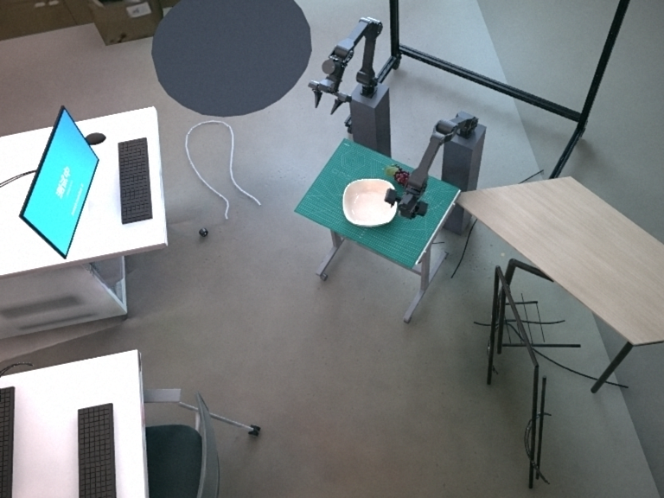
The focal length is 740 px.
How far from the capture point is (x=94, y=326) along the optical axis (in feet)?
12.953

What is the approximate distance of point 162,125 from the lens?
4522mm

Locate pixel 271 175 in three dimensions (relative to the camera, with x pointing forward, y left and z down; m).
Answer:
(4.284, 0.349, -0.424)

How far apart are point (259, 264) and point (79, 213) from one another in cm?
107.9

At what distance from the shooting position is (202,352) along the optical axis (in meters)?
3.826

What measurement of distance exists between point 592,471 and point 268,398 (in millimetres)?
1568

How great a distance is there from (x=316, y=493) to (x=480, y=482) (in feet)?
2.508

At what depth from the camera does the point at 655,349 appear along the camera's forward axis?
11.879 feet

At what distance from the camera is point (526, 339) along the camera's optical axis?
293.3 cm

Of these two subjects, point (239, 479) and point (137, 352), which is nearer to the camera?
point (137, 352)

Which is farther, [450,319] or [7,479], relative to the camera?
[450,319]

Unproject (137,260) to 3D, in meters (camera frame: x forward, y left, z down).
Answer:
(4.108, 1.086, 0.065)

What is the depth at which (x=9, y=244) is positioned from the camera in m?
3.312

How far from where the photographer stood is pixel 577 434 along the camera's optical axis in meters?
3.470

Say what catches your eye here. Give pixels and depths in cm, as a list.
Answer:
- white dish [372, 211]: 326.9 cm

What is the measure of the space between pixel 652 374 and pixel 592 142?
1.370 m

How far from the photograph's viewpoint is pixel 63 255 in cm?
315.1
